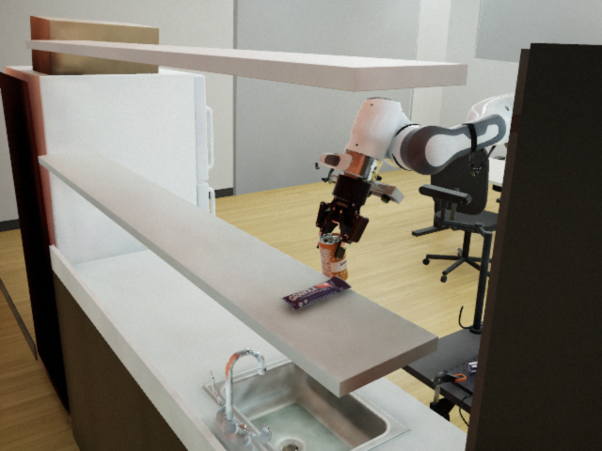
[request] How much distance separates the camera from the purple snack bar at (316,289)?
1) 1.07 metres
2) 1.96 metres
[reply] 1)
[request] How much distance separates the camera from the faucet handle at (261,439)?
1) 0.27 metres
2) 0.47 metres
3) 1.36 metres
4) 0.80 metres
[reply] 3)
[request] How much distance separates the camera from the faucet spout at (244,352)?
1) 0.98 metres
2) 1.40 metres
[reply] 2)
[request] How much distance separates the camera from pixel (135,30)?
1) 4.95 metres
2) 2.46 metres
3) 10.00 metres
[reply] 2)
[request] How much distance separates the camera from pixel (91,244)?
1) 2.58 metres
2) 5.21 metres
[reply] 1)
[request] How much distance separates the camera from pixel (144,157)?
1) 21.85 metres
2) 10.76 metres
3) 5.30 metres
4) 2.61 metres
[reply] 4)
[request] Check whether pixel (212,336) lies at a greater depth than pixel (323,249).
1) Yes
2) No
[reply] 1)
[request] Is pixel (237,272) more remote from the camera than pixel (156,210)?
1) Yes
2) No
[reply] 2)
